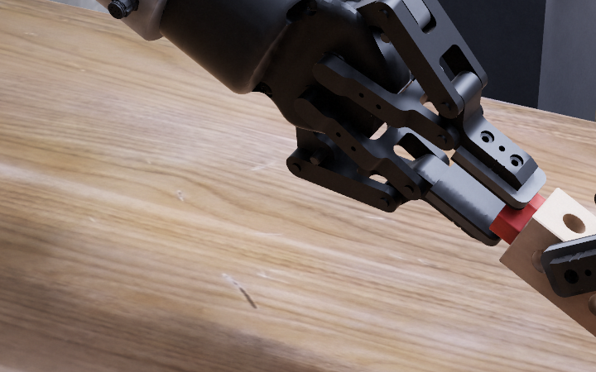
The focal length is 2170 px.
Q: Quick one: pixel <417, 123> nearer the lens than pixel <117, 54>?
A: Yep.
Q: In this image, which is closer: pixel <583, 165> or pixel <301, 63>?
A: Pixel <301, 63>.
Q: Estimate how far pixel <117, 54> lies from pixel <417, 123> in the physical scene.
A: 0.44 m.
